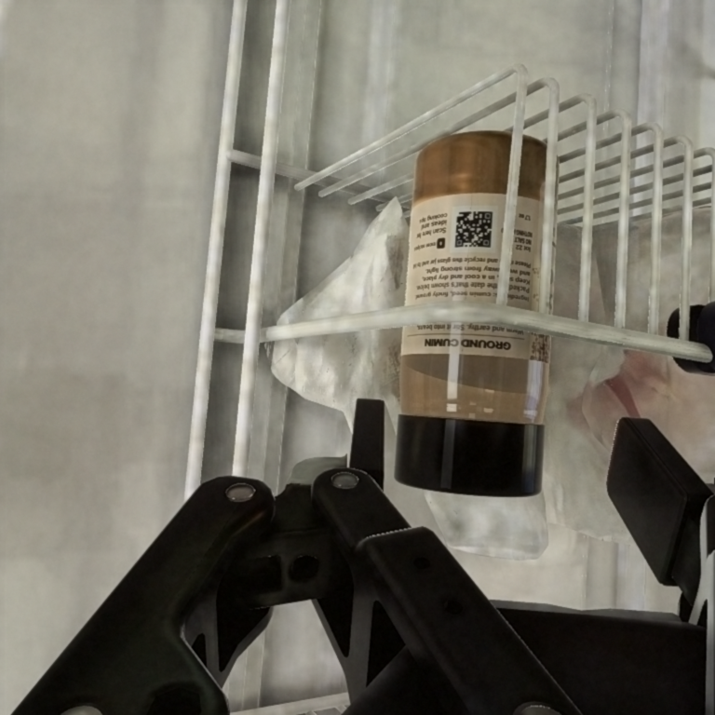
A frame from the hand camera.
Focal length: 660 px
Prompt: Which is farther from the spot the photo was taken from, pixel (x=42, y=599) or pixel (x=613, y=298)? Tell me briefly.
Response: Farther: pixel (x=613, y=298)

Prompt: Quick one: depth of pixel (x=397, y=60)? Tell me briefly.
Response: The camera is 11.1 in from pixel (x=397, y=60).

Prompt: how about pixel (x=631, y=366), is it farther than 7 in from the camera
Response: Yep.

Prompt: How much more depth does pixel (x=77, y=547) have than pixel (x=512, y=179)? Tell me briefly.
Response: Just about 2.4 in.

Prompt: Quick sanity check: pixel (x=675, y=220) more than 5.1 in out from the camera?
Response: Yep.

